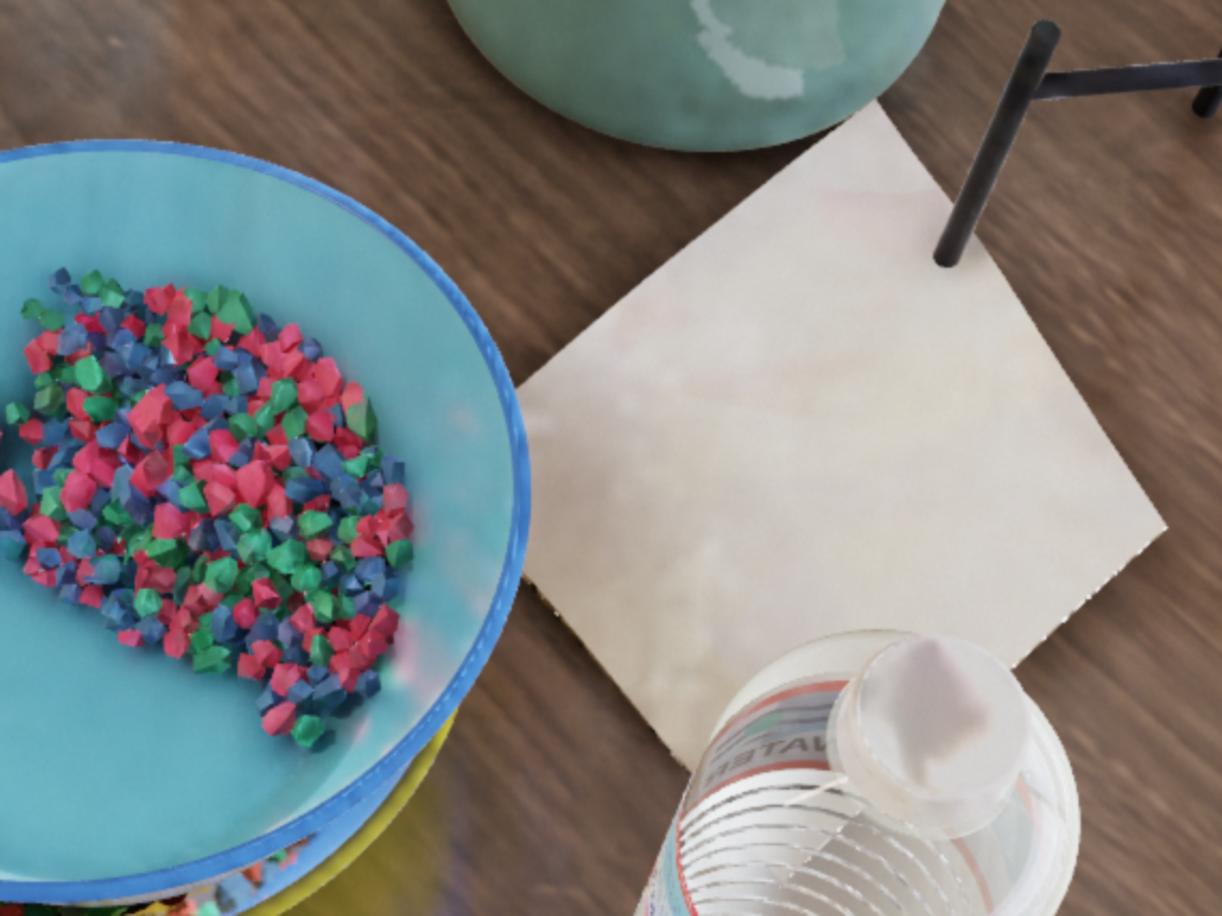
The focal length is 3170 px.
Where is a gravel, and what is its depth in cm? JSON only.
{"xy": [309, 523], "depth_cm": 65.8}
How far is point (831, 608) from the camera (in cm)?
70.0
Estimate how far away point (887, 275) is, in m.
0.73
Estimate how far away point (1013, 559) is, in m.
0.70
